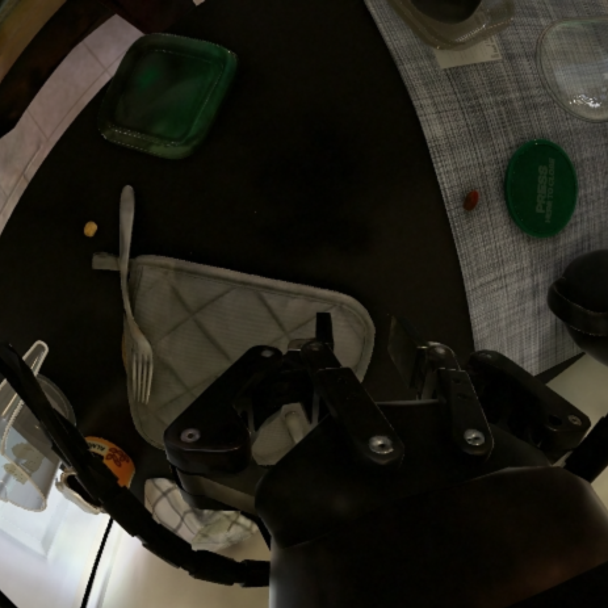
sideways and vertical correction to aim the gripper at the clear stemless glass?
6.5 inches to the right, 6.6 inches up.
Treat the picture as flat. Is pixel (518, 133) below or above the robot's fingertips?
Above.
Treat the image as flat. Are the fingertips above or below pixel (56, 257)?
Below.
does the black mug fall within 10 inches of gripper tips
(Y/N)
Y.
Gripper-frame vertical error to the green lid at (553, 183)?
4.0 inches up.
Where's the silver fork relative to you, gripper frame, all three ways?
6.5 inches to the left, 2.4 inches up, 2.9 inches forward.
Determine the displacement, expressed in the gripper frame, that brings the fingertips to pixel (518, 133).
5.7 inches to the right, 5.4 inches up, 3.4 inches forward.
